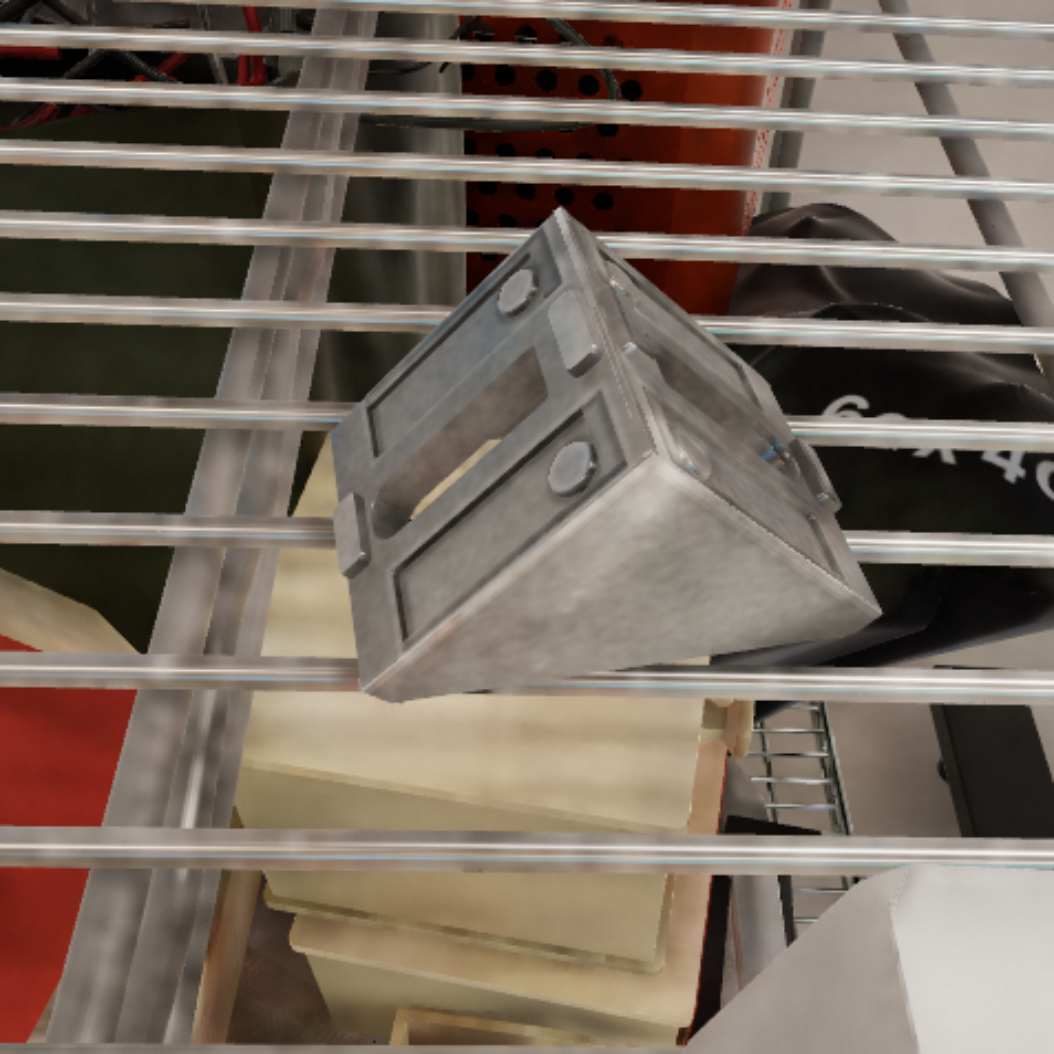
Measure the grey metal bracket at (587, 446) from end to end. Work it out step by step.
Physical span ~ 4.8 cm
Opposite edges: (553, 214), (621, 668)
Span in the image = sqrt((621 - 553)**2 + (668 - 214)**2) = 459 px
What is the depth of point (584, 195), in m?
0.659
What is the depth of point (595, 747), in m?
0.361
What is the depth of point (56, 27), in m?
0.215
